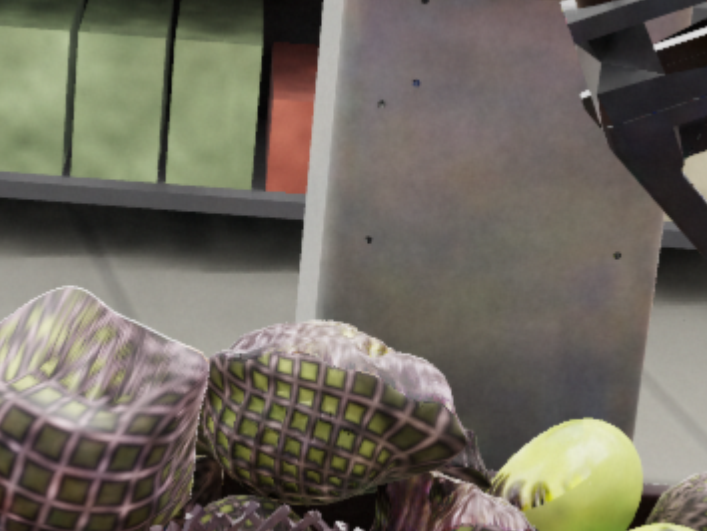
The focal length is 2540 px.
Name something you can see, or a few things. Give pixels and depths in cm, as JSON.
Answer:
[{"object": "netted fruit", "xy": [108, 396], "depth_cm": 86.9}]

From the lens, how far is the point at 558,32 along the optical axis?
1.35 meters

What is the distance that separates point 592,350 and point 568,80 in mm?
155

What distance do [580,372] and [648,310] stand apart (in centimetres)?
5.0

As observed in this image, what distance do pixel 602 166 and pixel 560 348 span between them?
0.11 metres

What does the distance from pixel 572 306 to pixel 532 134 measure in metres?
0.10

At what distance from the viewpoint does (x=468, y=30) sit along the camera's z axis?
134.4 cm

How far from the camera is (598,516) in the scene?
1154 millimetres

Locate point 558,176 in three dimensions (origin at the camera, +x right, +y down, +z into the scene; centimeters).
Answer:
(11.0, -4.8, 137.4)

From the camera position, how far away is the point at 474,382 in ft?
4.62

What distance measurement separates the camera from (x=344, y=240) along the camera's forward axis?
137.7 cm

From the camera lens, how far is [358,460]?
1072mm

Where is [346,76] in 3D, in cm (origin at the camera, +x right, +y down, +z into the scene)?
(-0.4, -10.0, 134.9)

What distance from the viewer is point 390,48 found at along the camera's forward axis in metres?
1.34

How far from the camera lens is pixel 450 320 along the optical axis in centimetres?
139.7
